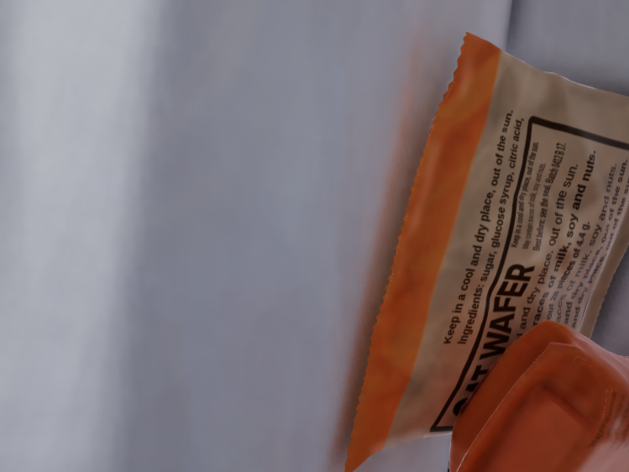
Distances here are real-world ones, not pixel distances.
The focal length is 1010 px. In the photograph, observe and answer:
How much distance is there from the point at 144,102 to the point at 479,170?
0.088 metres

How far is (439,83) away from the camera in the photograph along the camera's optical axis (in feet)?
0.648

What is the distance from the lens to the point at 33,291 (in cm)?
10.2

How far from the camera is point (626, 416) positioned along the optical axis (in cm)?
17.8

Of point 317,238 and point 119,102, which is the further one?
point 317,238

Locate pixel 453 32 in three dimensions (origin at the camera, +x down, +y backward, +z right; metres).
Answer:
(-0.041, -0.200, 0.028)

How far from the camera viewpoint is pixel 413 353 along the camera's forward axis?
185mm

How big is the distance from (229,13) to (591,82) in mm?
139

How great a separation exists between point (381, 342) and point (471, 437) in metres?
0.026

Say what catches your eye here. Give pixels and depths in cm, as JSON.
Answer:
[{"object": "small orange snack packet", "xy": [523, 460], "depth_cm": 18.0}]

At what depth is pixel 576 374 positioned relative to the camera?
0.574ft

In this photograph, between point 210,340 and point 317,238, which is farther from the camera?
point 317,238

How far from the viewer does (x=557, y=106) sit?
195 mm

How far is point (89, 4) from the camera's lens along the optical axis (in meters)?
0.099

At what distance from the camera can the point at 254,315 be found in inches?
5.72

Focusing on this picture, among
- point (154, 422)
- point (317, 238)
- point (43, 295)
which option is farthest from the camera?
point (317, 238)

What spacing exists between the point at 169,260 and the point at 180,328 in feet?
0.033

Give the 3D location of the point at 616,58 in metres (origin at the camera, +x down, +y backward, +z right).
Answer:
(-0.042, -0.236, 0.071)
